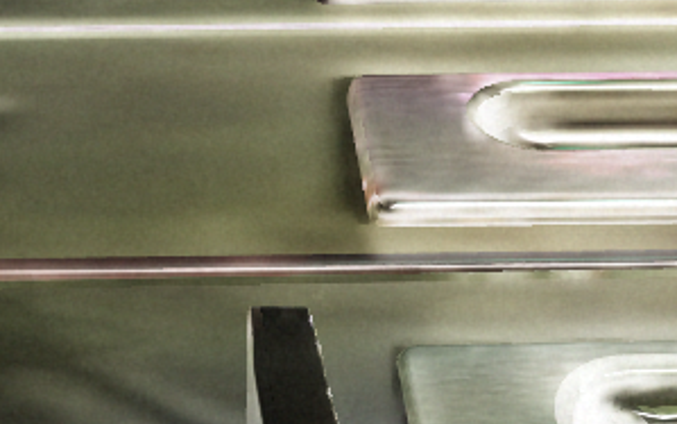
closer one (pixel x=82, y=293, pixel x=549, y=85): pixel x=82, y=293
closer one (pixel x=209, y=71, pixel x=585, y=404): pixel x=585, y=404
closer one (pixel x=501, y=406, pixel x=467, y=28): pixel x=501, y=406
